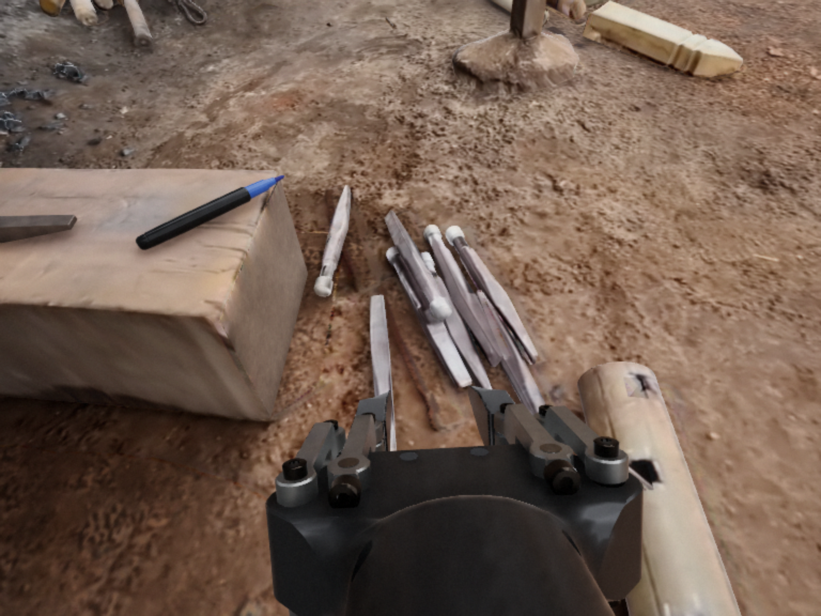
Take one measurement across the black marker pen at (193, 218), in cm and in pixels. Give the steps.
Actual size ≈ 13.7 cm
Opposite edges: (138, 245), (283, 175)
Size in pixels = √((283 − 138)² + (245 − 175)²) = 161 px
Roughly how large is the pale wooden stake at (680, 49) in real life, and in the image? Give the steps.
Actual size ≈ 29.3 cm
Opposite edges: (588, 15), (735, 70)
Size in pixels = √((735 − 588)² + (70 − 15)²) = 157 px
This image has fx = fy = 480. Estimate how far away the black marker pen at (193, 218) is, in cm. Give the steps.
Distance = focal length × actual size ÷ size in pixels = 480 × 13.7 ÷ 161 = 40.8 cm
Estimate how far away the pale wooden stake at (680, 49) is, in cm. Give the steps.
Distance = focal length × actual size ÷ size in pixels = 480 × 29.3 ÷ 157 = 89.6 cm
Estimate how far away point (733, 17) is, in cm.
106.0
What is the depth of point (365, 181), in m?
0.700
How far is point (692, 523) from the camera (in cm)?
30.7
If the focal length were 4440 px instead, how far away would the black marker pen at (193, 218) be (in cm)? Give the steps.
Distance = focal length × actual size ÷ size in pixels = 4440 × 13.7 ÷ 161 = 377.8 cm
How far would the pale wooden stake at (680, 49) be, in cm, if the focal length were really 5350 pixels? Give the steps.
Distance = focal length × actual size ÷ size in pixels = 5350 × 29.3 ÷ 157 = 998.4 cm
